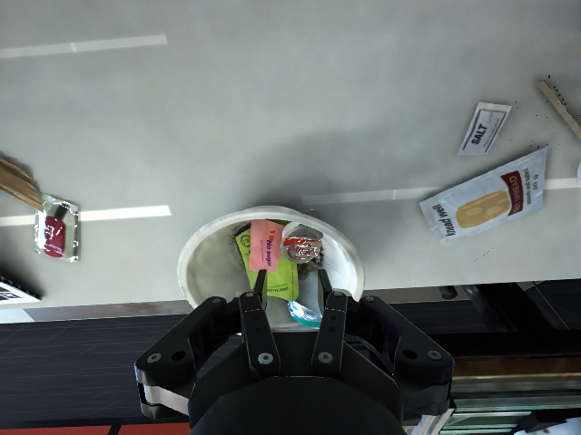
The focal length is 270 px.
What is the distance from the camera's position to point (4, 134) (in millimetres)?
208

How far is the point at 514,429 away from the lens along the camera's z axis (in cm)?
49.2

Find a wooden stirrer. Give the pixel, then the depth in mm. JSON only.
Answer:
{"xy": [544, 89], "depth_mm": 189}

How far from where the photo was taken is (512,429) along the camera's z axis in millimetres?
496

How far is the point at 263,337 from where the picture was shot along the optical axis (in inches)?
4.82

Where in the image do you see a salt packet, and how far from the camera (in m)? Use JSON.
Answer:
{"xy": [478, 140], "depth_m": 0.210}

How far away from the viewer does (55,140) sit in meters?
0.211

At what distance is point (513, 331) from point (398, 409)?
61.6 cm

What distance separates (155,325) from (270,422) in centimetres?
202.2

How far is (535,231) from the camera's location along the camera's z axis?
10.38 inches

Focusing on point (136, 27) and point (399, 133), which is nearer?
point (136, 27)

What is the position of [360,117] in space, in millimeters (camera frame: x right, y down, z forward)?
(53, -75, 202)

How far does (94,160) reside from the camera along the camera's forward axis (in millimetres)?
220

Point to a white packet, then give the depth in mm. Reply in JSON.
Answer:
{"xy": [501, 203], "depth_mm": 234}

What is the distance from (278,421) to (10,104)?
10.76 inches

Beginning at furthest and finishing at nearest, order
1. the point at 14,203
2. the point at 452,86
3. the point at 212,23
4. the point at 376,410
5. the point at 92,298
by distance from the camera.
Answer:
the point at 92,298 > the point at 14,203 > the point at 452,86 > the point at 212,23 > the point at 376,410

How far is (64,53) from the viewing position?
0.585ft

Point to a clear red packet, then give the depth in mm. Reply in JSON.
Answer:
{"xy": [61, 226], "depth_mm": 249}

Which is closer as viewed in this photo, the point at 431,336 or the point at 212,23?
the point at 212,23

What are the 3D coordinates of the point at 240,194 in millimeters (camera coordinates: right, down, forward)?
(-45, -20, 239)
